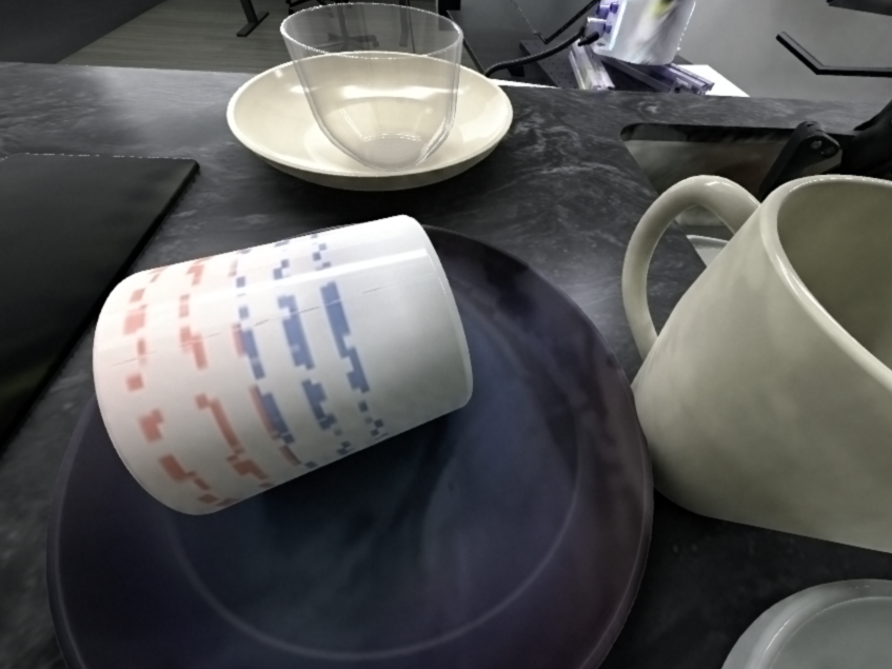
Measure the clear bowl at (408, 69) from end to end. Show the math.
True size ≈ 12.1 cm
Edge pixels: (358, 162), (375, 3)
Size in the image = √((375 - 358)² + (162 - 3)²) = 160 px
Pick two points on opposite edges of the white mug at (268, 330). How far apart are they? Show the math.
True size ≈ 7.1 cm
Edge pixels: (242, 249), (315, 469)
Size in the image = √((315 - 242)² + (469 - 249)²) = 232 px
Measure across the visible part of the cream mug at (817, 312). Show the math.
True size ≈ 9.9 cm
Edge pixels: (817, 175), (817, 538)
Size in the image = 538 - 175 = 363 px
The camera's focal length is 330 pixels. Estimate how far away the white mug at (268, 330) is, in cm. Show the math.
Distance = focal length · true size / size in the image = 330 · 7.1 / 232 = 10.1 cm
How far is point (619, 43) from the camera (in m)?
0.611
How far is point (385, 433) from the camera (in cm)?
10.8
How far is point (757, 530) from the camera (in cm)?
14.1
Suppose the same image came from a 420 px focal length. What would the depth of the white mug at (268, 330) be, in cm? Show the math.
Distance = focal length · true size / size in the image = 420 · 7.1 / 232 = 12.9 cm
